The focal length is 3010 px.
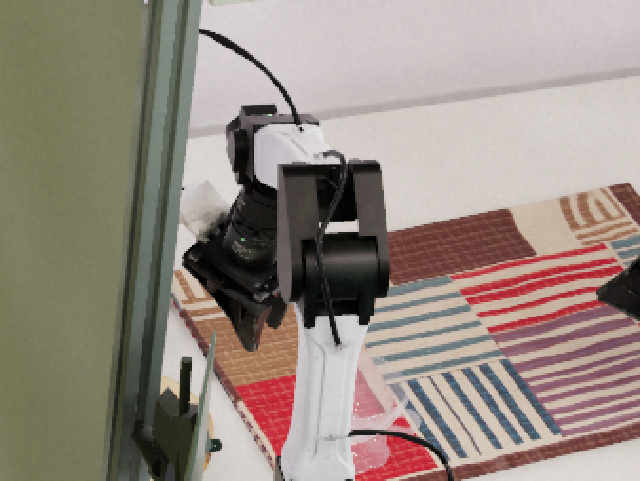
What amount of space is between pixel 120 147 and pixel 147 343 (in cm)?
16.9

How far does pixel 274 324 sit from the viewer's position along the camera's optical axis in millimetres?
3121

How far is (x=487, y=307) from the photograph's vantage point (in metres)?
3.316

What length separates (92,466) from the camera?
92.58 inches

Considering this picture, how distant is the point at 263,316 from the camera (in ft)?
9.980

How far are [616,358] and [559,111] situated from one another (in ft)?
1.500

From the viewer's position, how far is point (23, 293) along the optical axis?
2465 mm

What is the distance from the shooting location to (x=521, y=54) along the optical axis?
3680 millimetres

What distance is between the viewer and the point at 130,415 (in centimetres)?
227.4

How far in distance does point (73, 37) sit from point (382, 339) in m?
1.085

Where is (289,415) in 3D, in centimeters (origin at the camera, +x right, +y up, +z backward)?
(-3.2, -18.2, -313.6)

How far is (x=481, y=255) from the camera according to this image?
3387mm

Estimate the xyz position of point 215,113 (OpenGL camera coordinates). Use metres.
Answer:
(-0.124, 0.151, -3.558)

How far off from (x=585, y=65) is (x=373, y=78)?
0.289 metres

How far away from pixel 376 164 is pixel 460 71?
953 mm

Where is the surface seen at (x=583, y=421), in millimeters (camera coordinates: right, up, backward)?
(278, -190, -3185)

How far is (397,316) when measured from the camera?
10.777ft

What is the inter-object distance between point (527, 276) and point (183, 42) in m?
1.344
